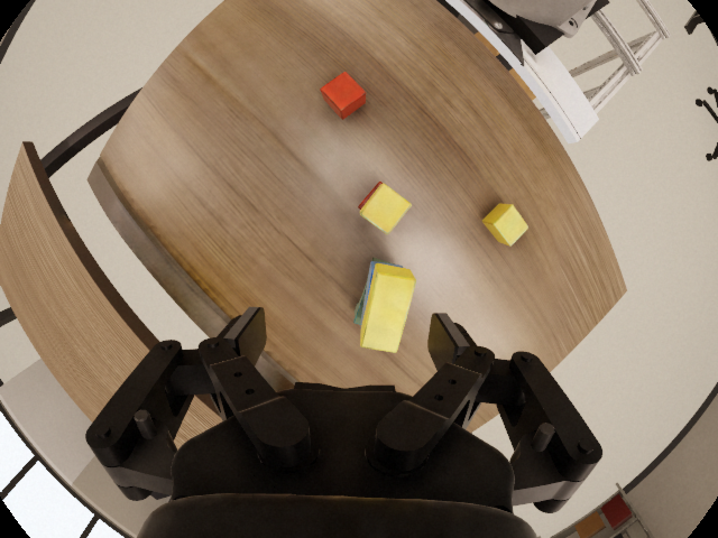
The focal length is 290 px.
Input: Work out whether the surface at column 449, row 295 or the yellow cube at pixel column 374, row 211 is the more distant one.
Output: The surface at column 449, row 295
Input: What's the camera's distance to the yellow bar at pixel column 389, row 302 (centimeters)?
Output: 20.8 cm
Input: Range to the surface at column 215, row 55 (centimeters)?
Output: 23.4 cm
Input: How far away from the viewer does the red cube at pixel column 351, row 94 sit (centimeters)?
Output: 22.3 cm
Input: What's the z-distance of the surface at column 95, row 368 from the camera (centimeters)?
Output: 18.3 cm
Input: Depth reading at the surface at column 232, row 81 (centimeters)?
Output: 24.4 cm
